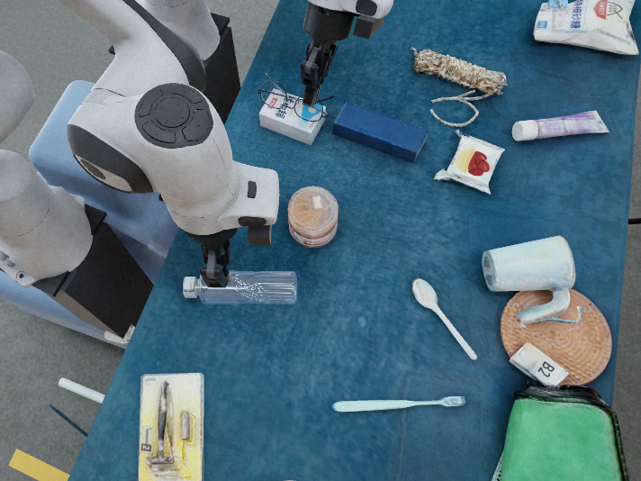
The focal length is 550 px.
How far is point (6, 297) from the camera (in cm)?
141.3
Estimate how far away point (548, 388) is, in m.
0.75
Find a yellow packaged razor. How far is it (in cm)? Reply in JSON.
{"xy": [182, 409], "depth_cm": 81.9}
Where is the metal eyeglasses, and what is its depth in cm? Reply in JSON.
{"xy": [276, 95], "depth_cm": 97.0}
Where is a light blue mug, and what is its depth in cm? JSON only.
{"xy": [524, 266], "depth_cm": 79.2}
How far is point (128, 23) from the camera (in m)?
0.56
